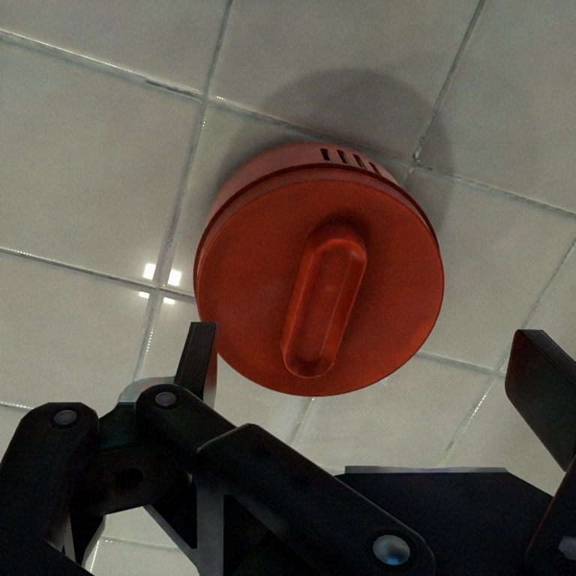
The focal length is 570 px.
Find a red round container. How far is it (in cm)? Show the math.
Position in the image: (319, 229)
Endpoints: (203, 234), (440, 311)
Span in pixels = √((440 − 203)² + (311 − 234)²) = 249 px
Actual span ≈ 11.9 cm
Depth = focal length × actual span ÷ span in pixels = 570 × 11.9 ÷ 249 = 27.2 cm
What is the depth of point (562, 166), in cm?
30.6
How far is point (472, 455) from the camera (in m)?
0.41
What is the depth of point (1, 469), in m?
0.09
